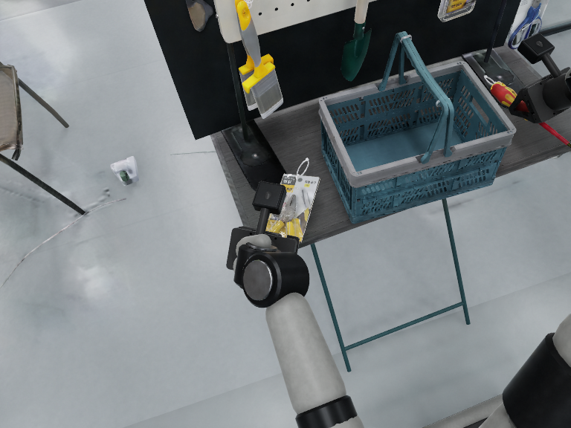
What's the camera's distance to the blue basket at pixel <372, 162> (centimeters)? Round it.
101
What's the straight distance from the garden trowel at pixel <360, 45> over to pixel <316, 257> (centimeters)? Round it.
66
quick q: the garden trowel at pixel <360, 45> under 50 cm from the cam? Reply YES or NO.
NO
Guess how far pixel <316, 257> is from the lens. Use centimeters. Round it.
136
